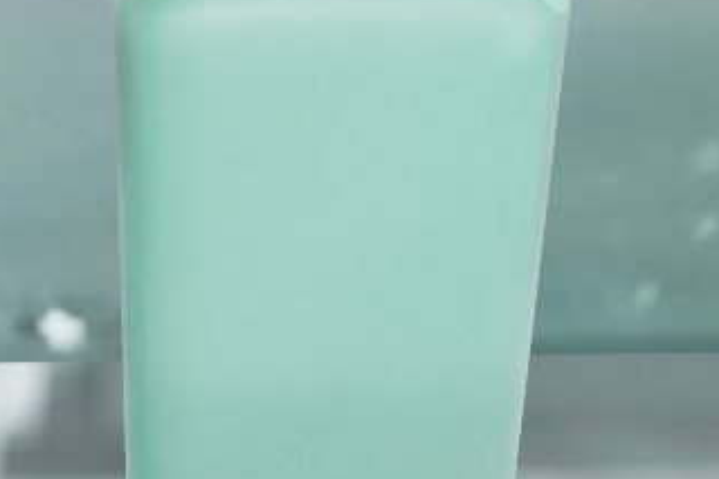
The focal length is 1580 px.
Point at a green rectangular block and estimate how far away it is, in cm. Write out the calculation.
Position in the image: (261, 217)
Edges: (123, 372), (527, 372)
Size in pixels = 527 - 123 = 404 px
Real size ≈ 2.0 cm
Depth = focal length * real size / size in pixels = 1580 * 2.0 / 404 = 7.8 cm
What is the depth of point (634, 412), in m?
0.24
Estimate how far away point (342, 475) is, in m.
0.08
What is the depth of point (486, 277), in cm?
7.5
